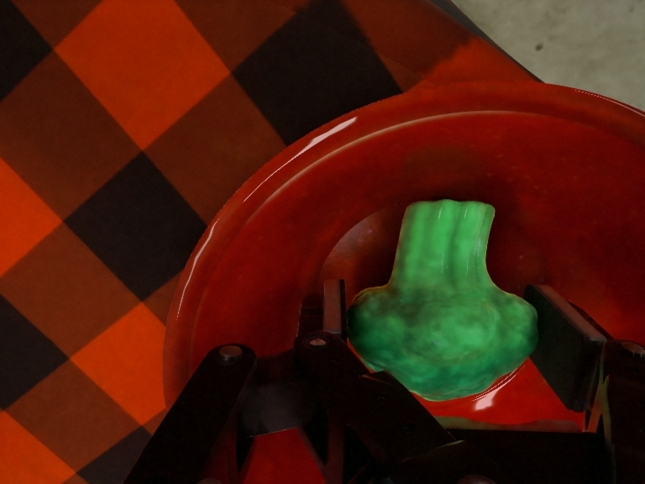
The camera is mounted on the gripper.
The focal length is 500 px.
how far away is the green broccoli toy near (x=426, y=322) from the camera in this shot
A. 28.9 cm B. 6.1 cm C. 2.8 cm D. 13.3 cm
D.
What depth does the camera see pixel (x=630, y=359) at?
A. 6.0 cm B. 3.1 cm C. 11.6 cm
C.
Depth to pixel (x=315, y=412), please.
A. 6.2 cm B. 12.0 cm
B.
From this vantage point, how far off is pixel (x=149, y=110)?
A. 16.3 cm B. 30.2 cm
A.
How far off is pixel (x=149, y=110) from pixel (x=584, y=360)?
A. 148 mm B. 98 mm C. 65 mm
A.
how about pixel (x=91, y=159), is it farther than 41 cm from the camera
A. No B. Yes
A.
